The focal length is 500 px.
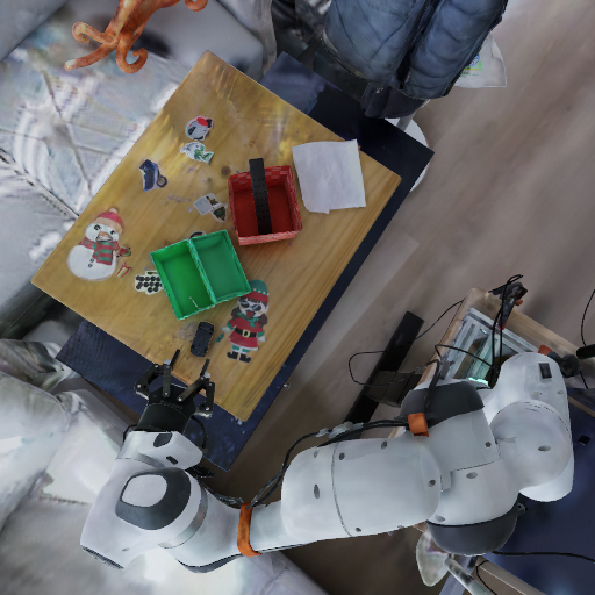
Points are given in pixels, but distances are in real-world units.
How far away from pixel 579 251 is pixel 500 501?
1820 millimetres

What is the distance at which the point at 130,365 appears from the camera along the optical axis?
147.7cm

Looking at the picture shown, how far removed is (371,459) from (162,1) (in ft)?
4.830

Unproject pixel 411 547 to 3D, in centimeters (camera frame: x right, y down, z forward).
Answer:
(43.1, 94.3, 186.9)

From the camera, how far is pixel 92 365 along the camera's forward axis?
4.812ft

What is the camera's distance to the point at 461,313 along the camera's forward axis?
1307mm

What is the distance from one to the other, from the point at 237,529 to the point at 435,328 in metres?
1.439

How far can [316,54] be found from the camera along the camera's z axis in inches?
81.38

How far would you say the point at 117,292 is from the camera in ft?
3.201

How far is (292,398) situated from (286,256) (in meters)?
1.002

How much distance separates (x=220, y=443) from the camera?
57.92 inches

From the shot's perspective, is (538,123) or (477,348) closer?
(477,348)

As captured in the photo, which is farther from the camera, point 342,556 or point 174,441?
point 342,556

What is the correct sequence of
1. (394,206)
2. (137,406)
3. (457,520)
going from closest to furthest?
(457,520) < (137,406) < (394,206)

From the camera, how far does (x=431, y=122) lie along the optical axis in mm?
2109

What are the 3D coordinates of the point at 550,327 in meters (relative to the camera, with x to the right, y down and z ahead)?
(1.037, 0.122, 2.037)

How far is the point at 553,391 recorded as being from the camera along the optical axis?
845 mm

